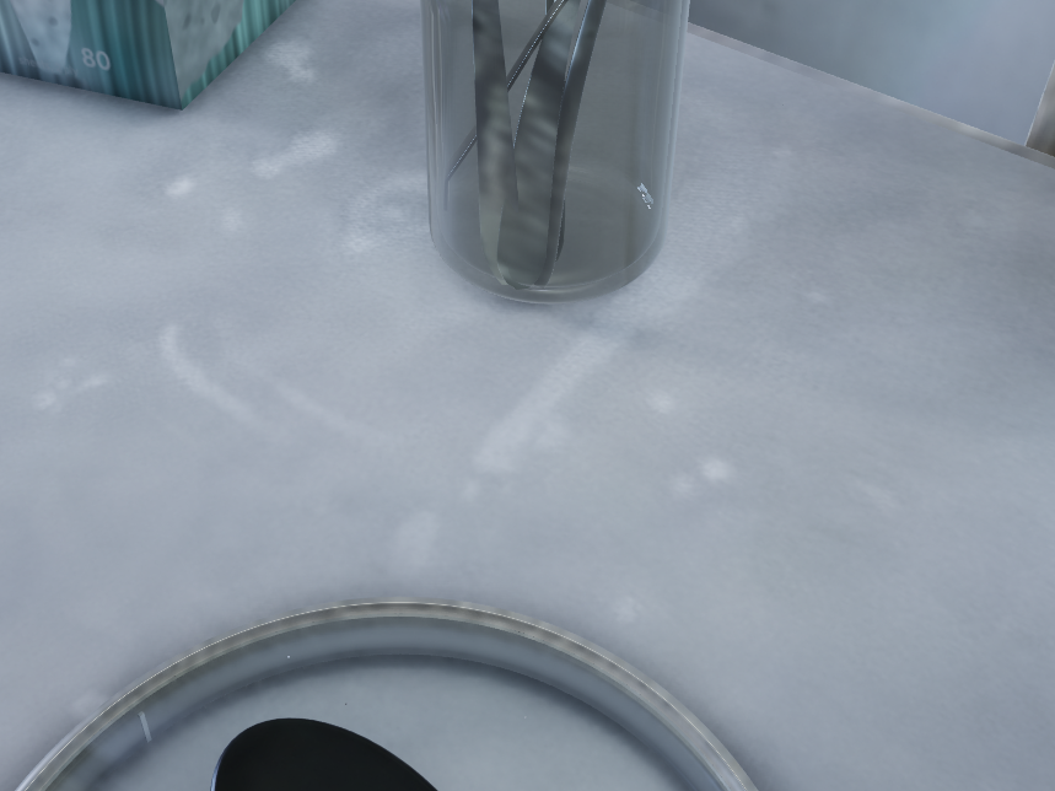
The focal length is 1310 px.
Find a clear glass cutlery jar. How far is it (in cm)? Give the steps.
Position in the image: (583, 62)
Edges: (421, 40), (684, 65)
Span in pixels = sqrt((684 - 421)**2 + (65 - 40)**2) = 264 px
Actual span ~ 7.6 cm
Depth = focal length * actual span / span in pixels = 1310 * 7.6 / 264 = 37.7 cm
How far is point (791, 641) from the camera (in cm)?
31.5
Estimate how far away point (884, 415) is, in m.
0.38
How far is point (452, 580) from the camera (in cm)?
33.0
